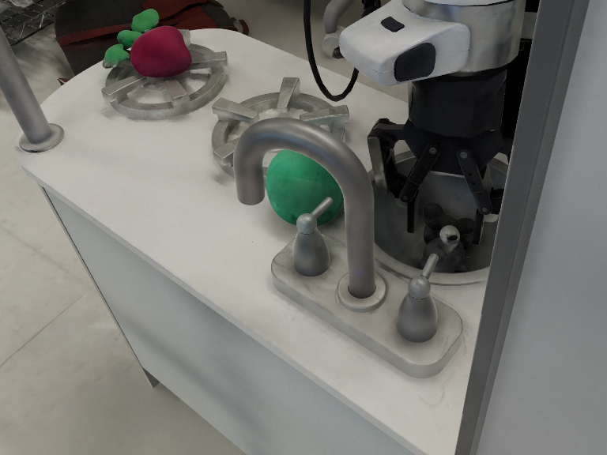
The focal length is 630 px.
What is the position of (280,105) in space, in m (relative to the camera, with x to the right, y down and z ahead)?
(-0.022, -0.121, 0.629)

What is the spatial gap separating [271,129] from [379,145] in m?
0.166

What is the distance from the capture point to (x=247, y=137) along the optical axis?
39.8cm

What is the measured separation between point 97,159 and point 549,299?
50.0cm

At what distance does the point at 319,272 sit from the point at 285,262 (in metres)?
0.031

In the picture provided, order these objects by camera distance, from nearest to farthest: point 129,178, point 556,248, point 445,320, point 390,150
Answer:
point 556,248 < point 445,320 < point 390,150 < point 129,178

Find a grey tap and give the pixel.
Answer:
[348,182]

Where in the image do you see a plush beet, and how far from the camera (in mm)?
(150,61), 668 mm

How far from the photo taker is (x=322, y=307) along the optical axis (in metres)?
0.471

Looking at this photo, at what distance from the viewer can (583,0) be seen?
0.162 meters

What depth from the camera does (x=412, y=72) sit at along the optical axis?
1.388 ft

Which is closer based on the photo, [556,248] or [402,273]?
[556,248]

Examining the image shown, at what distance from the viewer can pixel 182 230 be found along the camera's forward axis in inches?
22.02

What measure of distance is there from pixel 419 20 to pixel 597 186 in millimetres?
259

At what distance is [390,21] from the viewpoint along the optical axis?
0.434 meters

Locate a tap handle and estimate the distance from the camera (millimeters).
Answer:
[315,263], 481 millimeters

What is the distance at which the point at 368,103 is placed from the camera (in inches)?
25.97

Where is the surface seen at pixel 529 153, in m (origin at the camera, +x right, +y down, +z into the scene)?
(0.071, -0.023, 0.195)

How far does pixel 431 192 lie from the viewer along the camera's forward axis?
0.610 metres

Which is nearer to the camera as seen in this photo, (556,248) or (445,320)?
(556,248)
